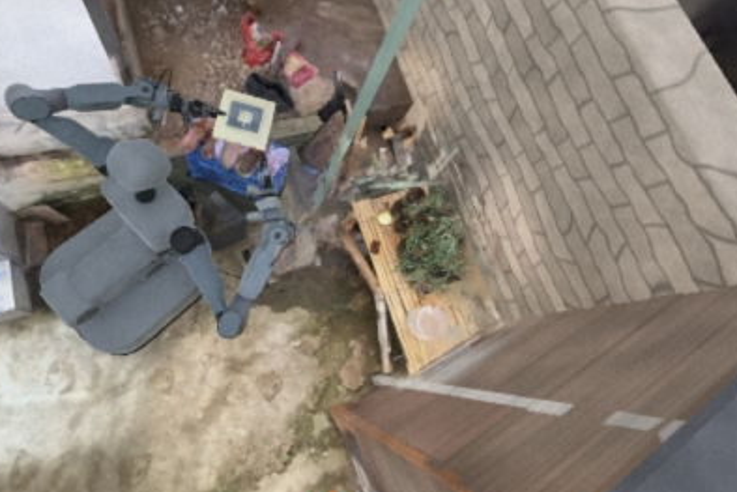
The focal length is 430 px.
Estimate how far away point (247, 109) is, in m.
1.636
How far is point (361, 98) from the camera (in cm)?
145.9
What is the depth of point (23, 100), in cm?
129.7
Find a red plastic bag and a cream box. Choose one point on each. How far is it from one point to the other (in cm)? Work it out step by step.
Red plastic bag: pixel (253, 38), depth ~ 212.5 cm
Cream box: pixel (242, 124), depth ~ 161.6 cm
Difference in the image plane ~ 52.9 cm
Depth difference = 212.5 - 161.6 = 50.9 cm
Distance = sqrt(difference in the image plane**2 + depth difference**2) = sqrt(52.9**2 + 50.9**2) = 73.4 cm
